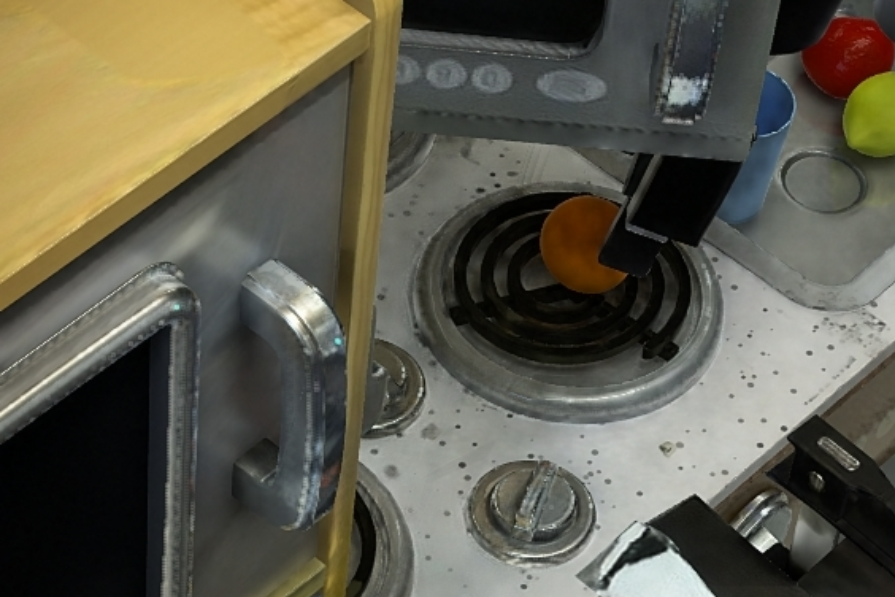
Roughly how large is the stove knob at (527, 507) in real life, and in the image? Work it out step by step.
Real span: about 3.6 cm
Opposite edges: (496, 523), (570, 486)
Span in pixels = sqrt((570 - 496)^2 + (523 - 486)^2) = 83 px
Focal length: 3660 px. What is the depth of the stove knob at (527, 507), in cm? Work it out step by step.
Depth = focal length * real span / span in pixels = 3660 * 3.6 / 83 = 158.7 cm
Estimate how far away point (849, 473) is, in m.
1.307
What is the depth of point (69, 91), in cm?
103.0
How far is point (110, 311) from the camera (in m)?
1.041
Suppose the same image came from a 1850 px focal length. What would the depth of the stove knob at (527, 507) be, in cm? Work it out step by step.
Depth = focal length * real span / span in pixels = 1850 * 3.6 / 83 = 80.2 cm
